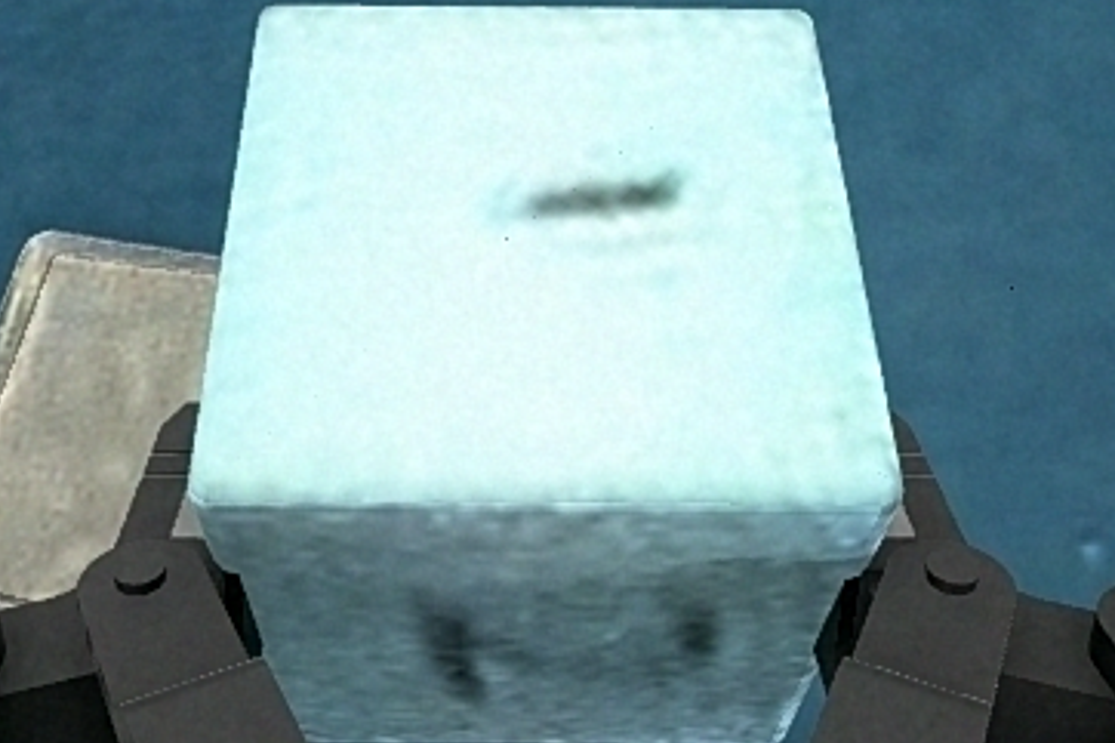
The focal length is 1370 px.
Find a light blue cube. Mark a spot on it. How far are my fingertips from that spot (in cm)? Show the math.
Where the fingertips would meet: at (532, 429), depth ≈ 17.5 cm
Light blue cube: at (445, 288), depth ≈ 14.3 cm
Ahead = object depth - fingertip depth = 14.3 - 17.5 = -3.2 cm
Right of the fingertips ≈ -1.0 cm
Down from the fingertips ≈ -1.9 cm
Straight-line distance = sqrt(ahead^2 + right^2 + down^2) = sqrt((-3.2)^2 + (-1.0)^2 + (-1.9)^2) = 3.9 cm
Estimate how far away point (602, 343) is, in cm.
13.9
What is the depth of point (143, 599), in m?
0.129
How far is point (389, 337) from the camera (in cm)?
13.9
